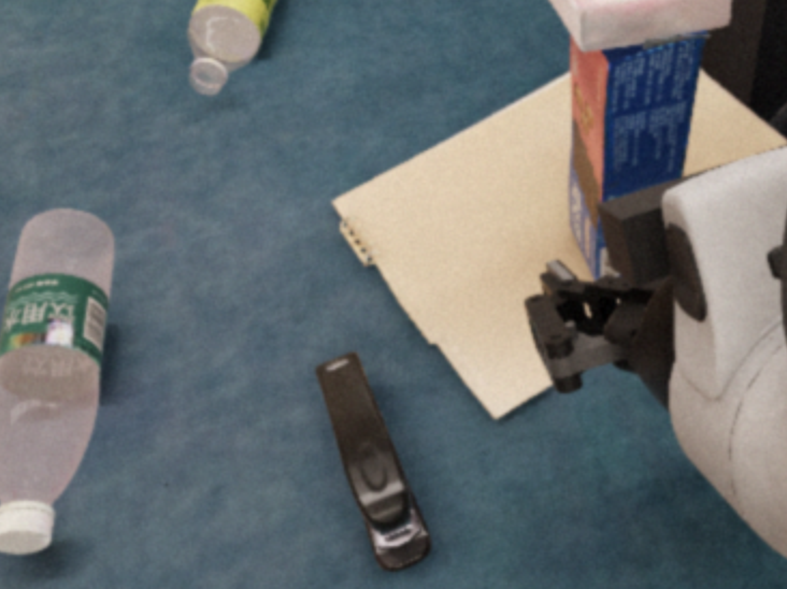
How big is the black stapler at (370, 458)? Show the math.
Actual span ≈ 12.2 cm
Edge pixels: (335, 359), (410, 567)
Span in pixels = √((410 − 335)² + (567 − 359)²) = 221 px
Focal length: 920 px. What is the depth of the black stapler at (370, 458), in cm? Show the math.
Distance = focal length × actual span / span in pixels = 920 × 12.2 / 221 = 50.8 cm
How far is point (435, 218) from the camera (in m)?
0.65
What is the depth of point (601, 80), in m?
0.45
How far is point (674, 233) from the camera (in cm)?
30.1
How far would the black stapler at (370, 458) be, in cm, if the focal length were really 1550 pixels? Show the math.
Distance = focal length × actual span / span in pixels = 1550 × 12.2 / 221 = 85.6 cm
